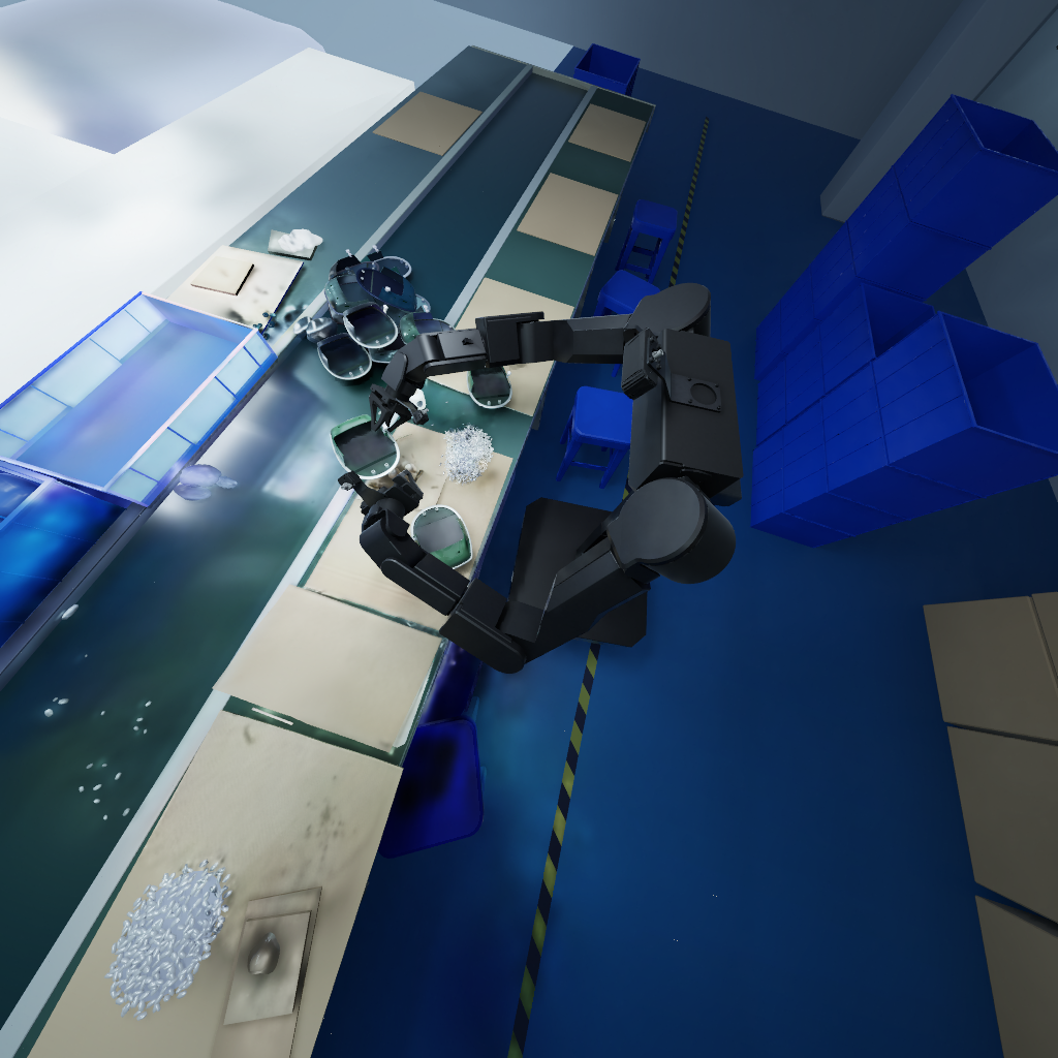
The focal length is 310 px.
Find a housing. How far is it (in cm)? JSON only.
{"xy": [398, 290], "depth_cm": 106.8}
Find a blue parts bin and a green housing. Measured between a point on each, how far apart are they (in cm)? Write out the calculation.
Blue parts bin: pixel (88, 415), depth ≈ 84.4 cm
Green housing: pixel (380, 460), depth ≈ 77.7 cm
Difference across the image ≈ 84.9 cm
Depth difference = 84.4 - 77.7 = 6.7 cm
Distance = √(difference across the image² + depth difference²) = √(84.9² + 6.7²) = 85.2 cm
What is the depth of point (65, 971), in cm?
51.4
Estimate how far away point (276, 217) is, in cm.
123.2
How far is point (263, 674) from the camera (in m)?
0.688
